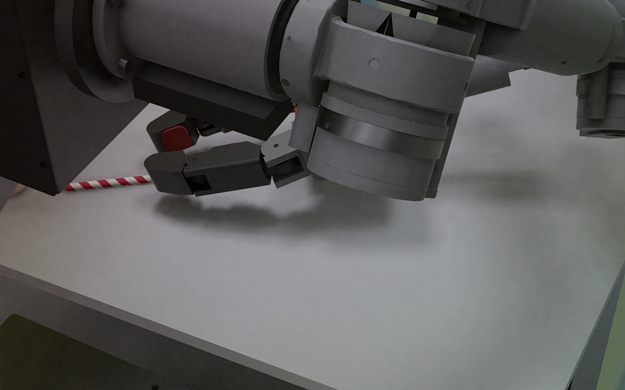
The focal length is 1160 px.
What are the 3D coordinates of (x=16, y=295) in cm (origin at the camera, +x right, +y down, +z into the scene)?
(-57.1, 19.3, 223.6)

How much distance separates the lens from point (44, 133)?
867mm

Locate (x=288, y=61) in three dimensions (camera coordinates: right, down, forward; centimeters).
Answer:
(-1.6, -8.9, 77.1)

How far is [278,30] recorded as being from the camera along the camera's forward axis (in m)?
0.776

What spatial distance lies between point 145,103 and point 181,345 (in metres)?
1.209

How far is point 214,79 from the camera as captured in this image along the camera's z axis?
2.682 ft

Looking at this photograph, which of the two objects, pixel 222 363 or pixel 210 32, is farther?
pixel 222 363

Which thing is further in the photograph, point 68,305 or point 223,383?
point 68,305

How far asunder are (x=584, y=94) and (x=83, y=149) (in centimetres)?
42.5

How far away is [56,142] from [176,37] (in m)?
0.149

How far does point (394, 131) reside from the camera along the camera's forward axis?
747mm

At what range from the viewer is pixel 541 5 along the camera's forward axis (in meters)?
0.822

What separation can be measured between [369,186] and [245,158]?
52.1cm

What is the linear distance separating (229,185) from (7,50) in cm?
49.1

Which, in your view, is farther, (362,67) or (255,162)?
(255,162)

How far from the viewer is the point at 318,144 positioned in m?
0.776

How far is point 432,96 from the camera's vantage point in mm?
743

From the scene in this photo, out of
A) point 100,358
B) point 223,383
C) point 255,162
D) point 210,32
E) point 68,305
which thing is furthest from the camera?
point 68,305

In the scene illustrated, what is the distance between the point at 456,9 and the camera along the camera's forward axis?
2.433 feet

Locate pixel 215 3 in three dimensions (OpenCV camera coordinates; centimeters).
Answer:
(-6.6, -12.9, 78.2)

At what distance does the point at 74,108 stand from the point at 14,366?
78.9 cm

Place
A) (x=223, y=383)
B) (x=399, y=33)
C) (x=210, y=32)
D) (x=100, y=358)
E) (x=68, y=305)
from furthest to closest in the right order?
(x=68, y=305) → (x=223, y=383) → (x=100, y=358) → (x=210, y=32) → (x=399, y=33)

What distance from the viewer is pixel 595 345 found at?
2.121 meters
